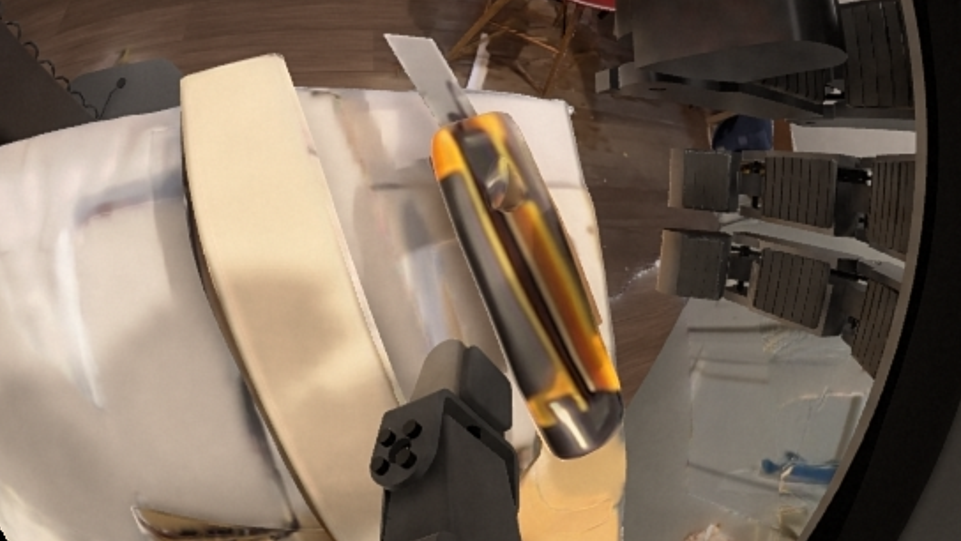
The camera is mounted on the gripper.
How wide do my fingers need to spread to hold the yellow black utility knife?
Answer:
4.4 centimetres.
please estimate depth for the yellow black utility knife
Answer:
15.0 centimetres.
